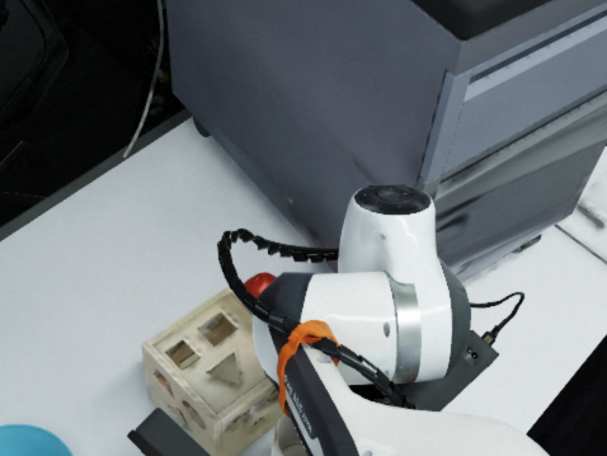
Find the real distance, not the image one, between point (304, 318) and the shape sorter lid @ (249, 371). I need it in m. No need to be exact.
About 0.4 metres apart.
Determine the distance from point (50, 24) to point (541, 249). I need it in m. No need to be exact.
They're about 1.2 metres apart.
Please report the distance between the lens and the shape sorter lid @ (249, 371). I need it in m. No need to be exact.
Depth: 1.0 metres.
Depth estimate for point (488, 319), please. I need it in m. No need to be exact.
Estimated at 1.3 metres.
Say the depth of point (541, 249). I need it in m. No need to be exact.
Somewhere near 1.4 metres.
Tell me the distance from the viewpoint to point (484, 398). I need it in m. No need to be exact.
I'd estimate 1.2 metres.
